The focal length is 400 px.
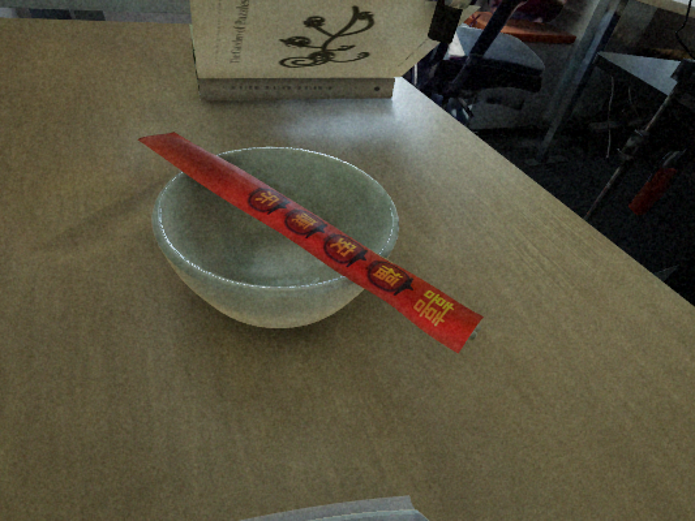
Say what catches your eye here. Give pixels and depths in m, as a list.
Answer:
- chair [453,77]: 1.552 m

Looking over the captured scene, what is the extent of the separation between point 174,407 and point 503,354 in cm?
18.7

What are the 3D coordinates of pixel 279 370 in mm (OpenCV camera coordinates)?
(-37, 60, 217)

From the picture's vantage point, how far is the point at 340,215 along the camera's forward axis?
0.270 m

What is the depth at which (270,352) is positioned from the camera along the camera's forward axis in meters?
0.225

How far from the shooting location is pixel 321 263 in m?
0.264

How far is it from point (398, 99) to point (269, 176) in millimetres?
317

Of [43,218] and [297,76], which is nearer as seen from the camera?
[43,218]

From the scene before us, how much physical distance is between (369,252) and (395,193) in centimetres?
17.5

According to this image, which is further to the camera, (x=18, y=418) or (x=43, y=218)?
(x=43, y=218)

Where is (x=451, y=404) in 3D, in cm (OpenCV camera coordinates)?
(5.7, 7.8, 21.4)

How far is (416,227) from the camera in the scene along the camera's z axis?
32.5 cm

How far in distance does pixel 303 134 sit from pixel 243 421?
0.998ft

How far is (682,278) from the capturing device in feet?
1.811

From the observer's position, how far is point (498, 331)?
25.5 centimetres

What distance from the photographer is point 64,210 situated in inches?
11.36

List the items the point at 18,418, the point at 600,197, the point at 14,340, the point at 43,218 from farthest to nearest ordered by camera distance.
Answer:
the point at 600,197, the point at 43,218, the point at 14,340, the point at 18,418

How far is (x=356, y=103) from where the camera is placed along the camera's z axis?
0.493 meters
